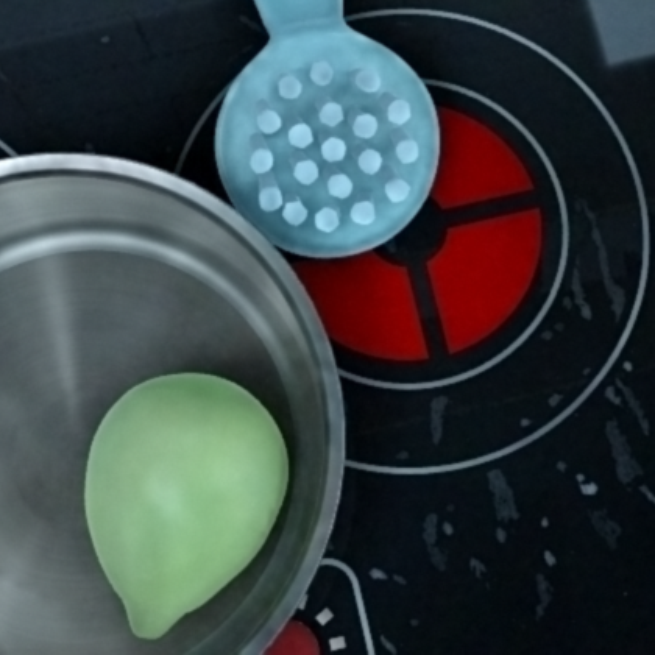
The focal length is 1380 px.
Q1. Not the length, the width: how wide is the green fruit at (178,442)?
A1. 0.036m

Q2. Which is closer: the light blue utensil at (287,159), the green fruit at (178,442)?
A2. the green fruit

